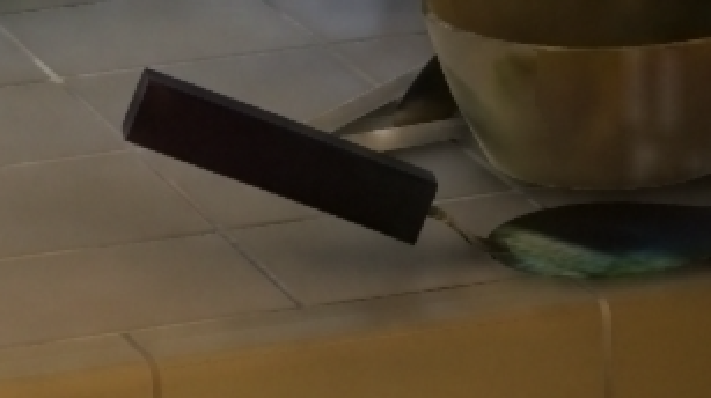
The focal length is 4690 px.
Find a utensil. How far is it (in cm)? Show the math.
Position in the image: (191, 135)
Edges: (125, 118), (701, 260)
Size in the image = sqrt((701 - 125)^2 + (260 - 118)^2) = 593 px
Physical size ≈ 20.1 cm
Depth = focal length * physical size / size in the image = 4690 * 20.1 / 593 = 159.0 cm
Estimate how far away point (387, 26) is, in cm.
191.4
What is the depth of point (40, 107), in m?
1.836
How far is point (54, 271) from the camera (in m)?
1.636
